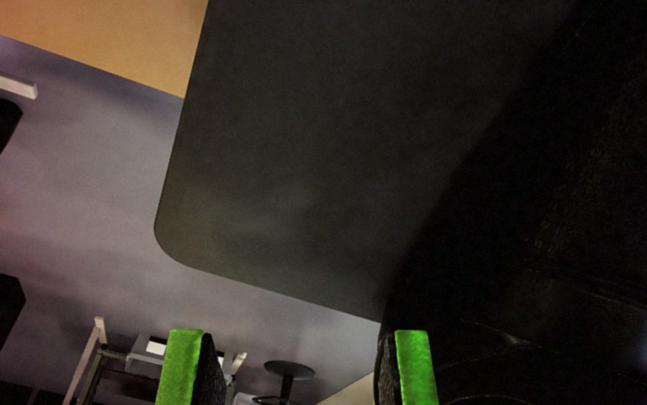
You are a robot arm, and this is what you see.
- Along the viewing direction, how far away is the spot at pixel (579, 256)?
- Approximately 0.152 metres.
- I'm trying to tell which is farther from the camera, the spot at pixel (558, 335) or the spot at pixel (246, 52).
- The spot at pixel (246, 52).
- the depth at the spot at pixel (468, 105)?
- Approximately 0.200 metres.
- Next: the spot at pixel (264, 90) or the spot at pixel (646, 22), which is closer to the camera?
- The spot at pixel (646, 22).
- the depth at the spot at pixel (492, 402)?
- Approximately 0.256 metres.
